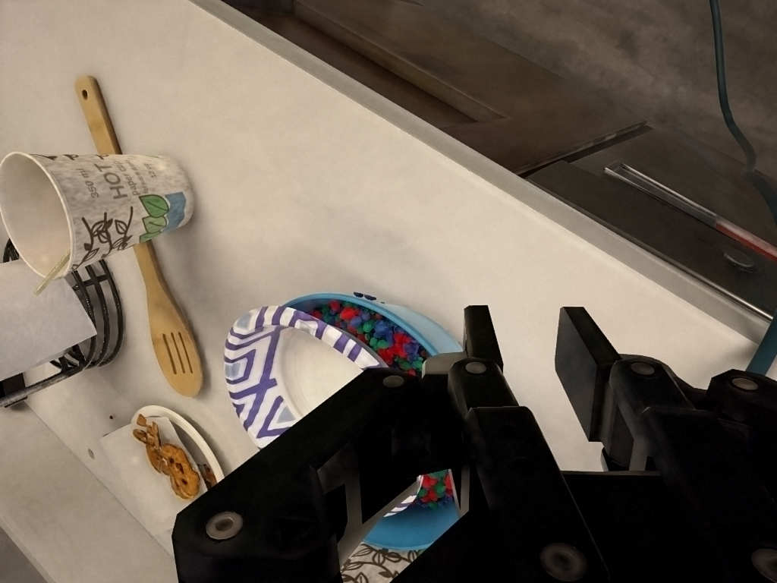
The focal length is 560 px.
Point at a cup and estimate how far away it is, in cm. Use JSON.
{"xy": [139, 193], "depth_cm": 41.5}
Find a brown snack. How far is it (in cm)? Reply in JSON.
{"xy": [186, 475], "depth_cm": 56.7}
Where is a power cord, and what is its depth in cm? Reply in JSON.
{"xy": [765, 192], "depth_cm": 38.2}
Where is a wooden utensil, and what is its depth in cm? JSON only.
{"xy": [187, 369], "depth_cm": 53.0}
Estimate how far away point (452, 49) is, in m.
0.780
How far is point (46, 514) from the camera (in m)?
0.659
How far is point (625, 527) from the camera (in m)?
0.083
